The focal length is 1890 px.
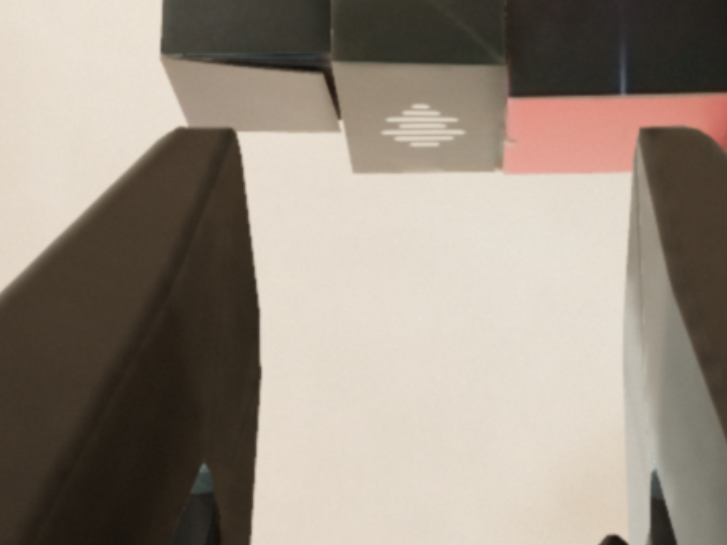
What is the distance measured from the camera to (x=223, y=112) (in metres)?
1.157

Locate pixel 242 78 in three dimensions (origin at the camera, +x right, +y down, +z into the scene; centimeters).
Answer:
(-7.0, -11.2, 109.2)

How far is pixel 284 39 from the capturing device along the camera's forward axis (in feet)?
3.505

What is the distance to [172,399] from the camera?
0.067m

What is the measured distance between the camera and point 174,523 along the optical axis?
6.9 cm

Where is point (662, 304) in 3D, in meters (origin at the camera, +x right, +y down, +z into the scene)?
(0.011, 0.001, 0.068)

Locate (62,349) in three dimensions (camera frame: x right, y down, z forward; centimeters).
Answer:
(-0.9, 0.2, 6.1)

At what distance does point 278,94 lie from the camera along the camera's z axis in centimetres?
111.5

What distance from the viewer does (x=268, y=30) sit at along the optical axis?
1.070m

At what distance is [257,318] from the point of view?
89 millimetres

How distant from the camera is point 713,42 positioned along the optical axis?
1.017 meters

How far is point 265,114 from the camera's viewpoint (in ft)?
3.790
